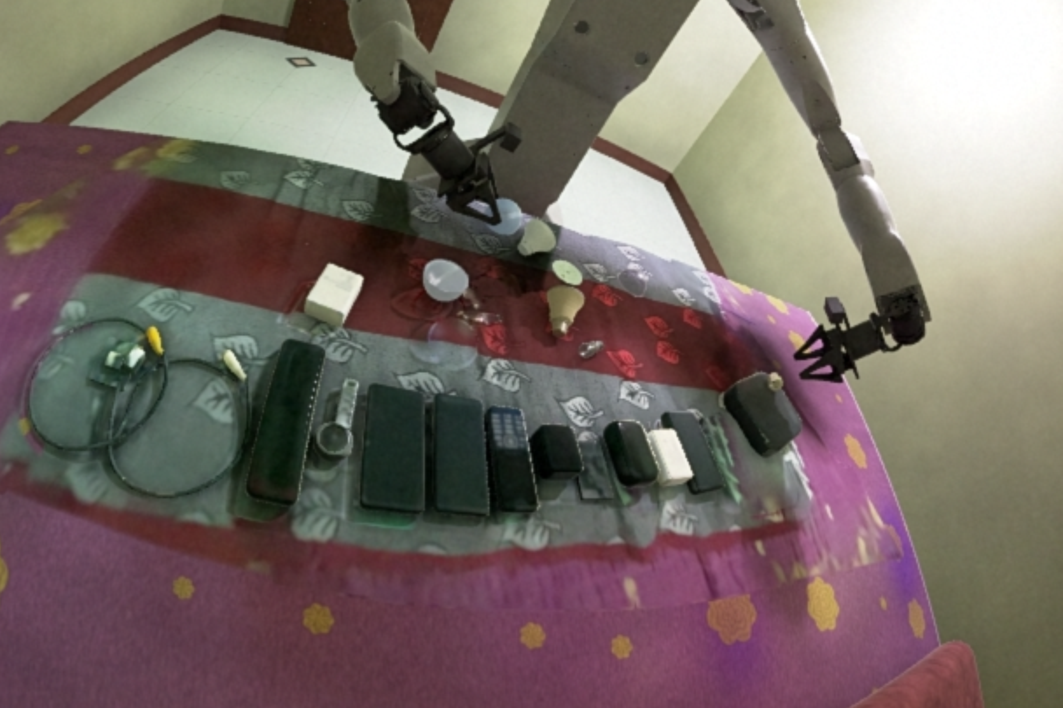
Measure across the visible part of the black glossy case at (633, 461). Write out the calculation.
Physical span ≈ 8.8 cm
Edge pixels: (620, 419), (642, 487)
Span in the image = √((642 - 620)² + (487 - 419)²) = 71 px
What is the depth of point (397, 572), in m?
0.38
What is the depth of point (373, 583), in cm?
35.9
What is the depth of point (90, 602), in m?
0.22
